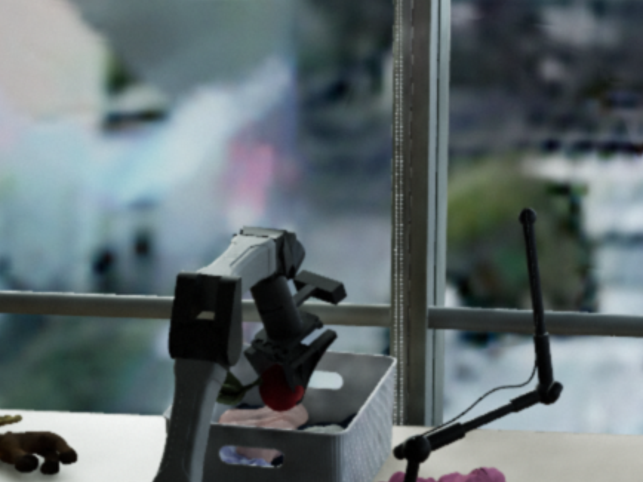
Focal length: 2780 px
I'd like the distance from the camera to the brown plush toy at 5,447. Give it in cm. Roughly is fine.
442 cm
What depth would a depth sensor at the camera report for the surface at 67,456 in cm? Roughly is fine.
439 cm
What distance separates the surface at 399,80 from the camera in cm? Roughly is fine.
451 cm
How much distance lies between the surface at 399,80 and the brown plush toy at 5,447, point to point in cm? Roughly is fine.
87 cm
